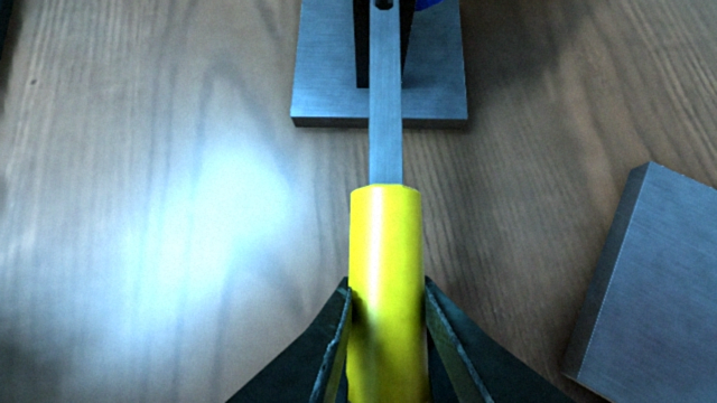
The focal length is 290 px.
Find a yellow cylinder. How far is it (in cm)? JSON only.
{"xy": [378, 317], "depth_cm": 7.6}
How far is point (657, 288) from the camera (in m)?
0.148
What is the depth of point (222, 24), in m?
0.220
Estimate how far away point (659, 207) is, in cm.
16.0
